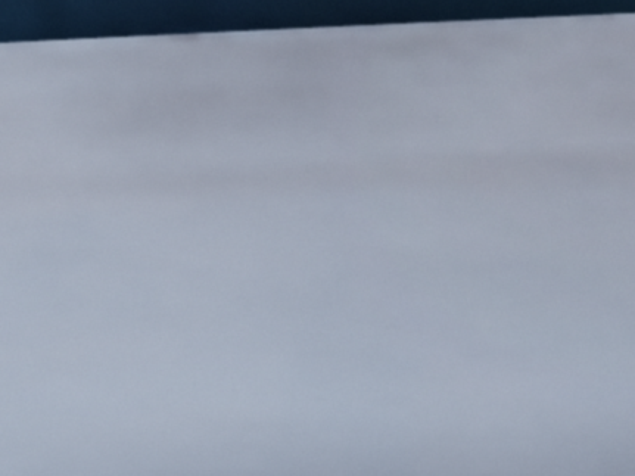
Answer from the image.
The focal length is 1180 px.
Prompt: what depth is the spot at (615, 131) at
A rough figure will do. Reply in plain English.
Response: Its depth is about 22 centimetres.

Prompt: In this picture, how far from the camera is the spot at (364, 417)? A rough figure will do. Reply in plain English.
Response: Roughly 14 centimetres from the viewpoint.

Prompt: how far the spot at (593, 28) from the spot at (455, 413)
A rough figure will do. Reply in plain English.
Response: Roughly 14 centimetres in a straight line.

